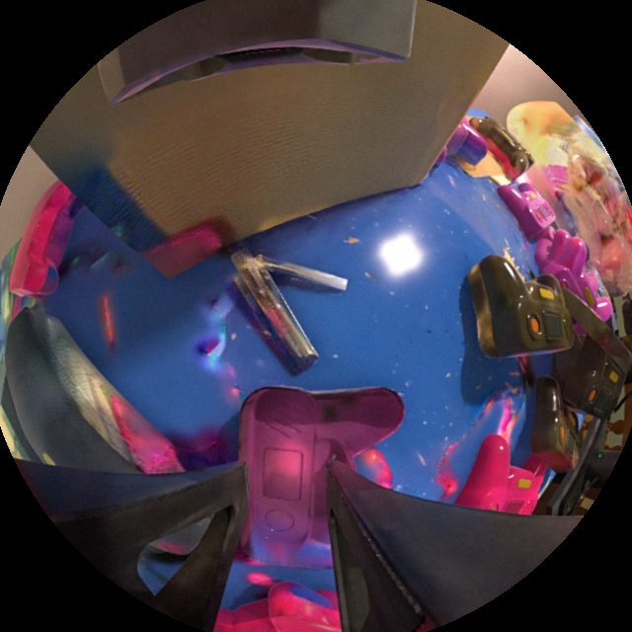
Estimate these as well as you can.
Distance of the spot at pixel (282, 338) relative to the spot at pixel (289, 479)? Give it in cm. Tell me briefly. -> From the spot at pixel (289, 479) to the spot at pixel (282, 338) it is 8 centimeters.
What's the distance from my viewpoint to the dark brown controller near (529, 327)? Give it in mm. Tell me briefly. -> The z-distance from the camera to the dark brown controller near (529, 327) is 102 millimeters.
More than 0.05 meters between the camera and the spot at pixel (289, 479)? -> Yes.
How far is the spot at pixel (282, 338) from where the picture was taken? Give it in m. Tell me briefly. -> The distance between the lens and the spot at pixel (282, 338) is 0.13 meters.
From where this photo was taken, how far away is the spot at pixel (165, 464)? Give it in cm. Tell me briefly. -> From the viewpoint of this photo, the spot at pixel (165, 464) is 8 centimeters away.
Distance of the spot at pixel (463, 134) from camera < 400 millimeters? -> Yes.
